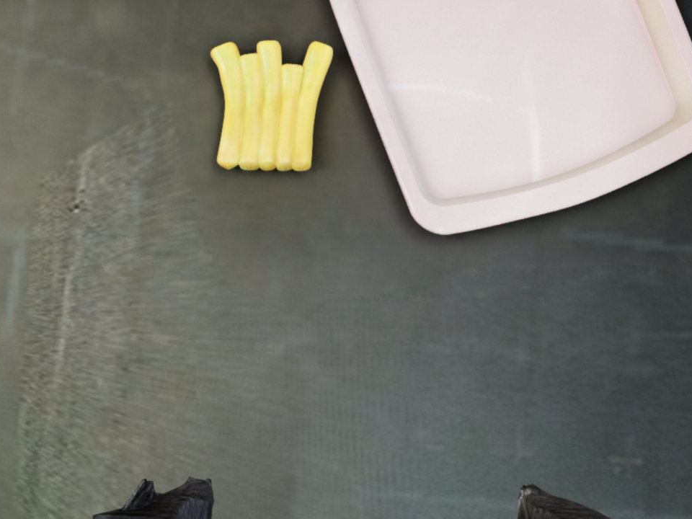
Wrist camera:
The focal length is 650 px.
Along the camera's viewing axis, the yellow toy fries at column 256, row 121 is 28.9 cm out.
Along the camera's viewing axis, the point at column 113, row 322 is 29.1 cm out.
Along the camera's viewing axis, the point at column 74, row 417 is 28.6 cm out.
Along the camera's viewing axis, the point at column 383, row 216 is 29.9 cm out.
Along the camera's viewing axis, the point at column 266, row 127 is 28.9 cm out.
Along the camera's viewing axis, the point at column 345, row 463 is 28.8 cm out.
